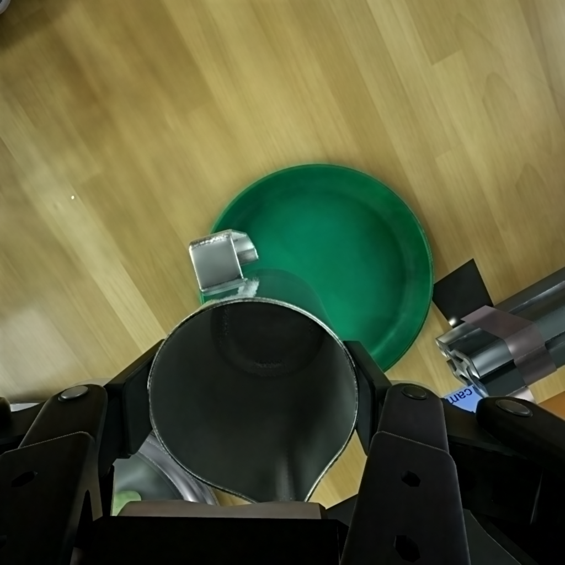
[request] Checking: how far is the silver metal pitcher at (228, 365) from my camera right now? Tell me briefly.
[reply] The distance between the lens and the silver metal pitcher at (228, 365) is 159 millimeters.
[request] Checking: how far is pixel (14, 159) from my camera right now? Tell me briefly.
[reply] The distance between the lens and pixel (14, 159) is 211 millimeters.
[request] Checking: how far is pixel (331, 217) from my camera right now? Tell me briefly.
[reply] The distance between the lens and pixel (331, 217) is 219 millimeters.
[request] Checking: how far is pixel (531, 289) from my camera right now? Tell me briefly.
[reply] The distance between the lens and pixel (531, 289) is 229 millimeters.
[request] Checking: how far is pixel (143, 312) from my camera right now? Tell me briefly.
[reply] The distance between the lens and pixel (143, 312) is 231 millimeters.
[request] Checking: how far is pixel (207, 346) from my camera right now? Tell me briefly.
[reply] The distance between the lens and pixel (207, 346) is 145 millimeters.
